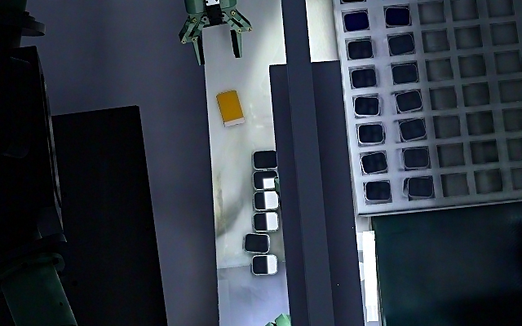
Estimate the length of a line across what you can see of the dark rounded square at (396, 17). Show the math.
Physical size ≈ 4.8 cm
Edges: (384, 17), (410, 17)
Apparent size = 410 − 384 = 26 px
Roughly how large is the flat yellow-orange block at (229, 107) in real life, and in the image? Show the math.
Physical size ≈ 6.6 cm
Edges: (225, 92), (235, 124)
Apparent size = √((235 − 225)² + (124 − 92)²) = 34 px
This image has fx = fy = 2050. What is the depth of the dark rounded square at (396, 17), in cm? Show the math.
Depth = focal length × physical size / apparent size = 2050 × 4.8 / 26 = 378.5 cm
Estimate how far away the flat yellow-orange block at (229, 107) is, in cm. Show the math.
Depth = focal length × physical size / apparent size = 2050 × 6.6 / 34 = 397.9 cm
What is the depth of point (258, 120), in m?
3.905
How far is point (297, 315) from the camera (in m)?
3.396
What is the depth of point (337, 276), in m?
3.413
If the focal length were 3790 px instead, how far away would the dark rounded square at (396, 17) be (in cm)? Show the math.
Depth = focal length × physical size / apparent size = 3790 × 4.8 / 26 = 699.7 cm
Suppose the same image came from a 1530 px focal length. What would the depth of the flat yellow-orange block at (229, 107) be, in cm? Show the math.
Depth = focal length × physical size / apparent size = 1530 × 6.6 / 34 = 297.0 cm
